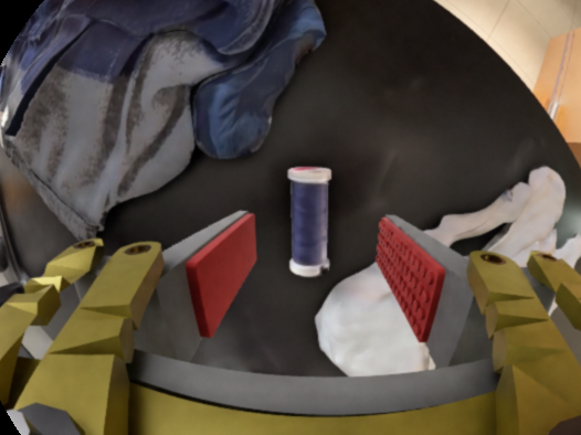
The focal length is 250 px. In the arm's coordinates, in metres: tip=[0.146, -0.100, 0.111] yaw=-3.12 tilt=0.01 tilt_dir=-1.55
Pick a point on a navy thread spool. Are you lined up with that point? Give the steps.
Navy thread spool: at (307, 229)
Where the gripper would land: (316, 225)
Offset right in the image ≈ -0.005 m
Offset up in the image ≈ -0.002 m
Image right, in the arm's axes = (cos(yaw), sin(yaw)) = (cos(-3.12), sin(-3.12)) = (-1.000, -0.022)
Image up, in the arm's axes = (-sin(yaw), cos(yaw)) = (0.022, -1.000)
Move = offset right · image right + offset up · image up = -0.005 · (-1.000, -0.022) + (-0.002) · (0.022, -1.000) = (0.005, 0.002) m
New position = tip + move = (0.146, -0.100) + (0.005, 0.002) = (0.151, -0.098) m
Length of the move = √(0.005² + 0.002²) = 0.005 m
Lined up (within 0.02 m)? 0.005 < 0.02, so yes
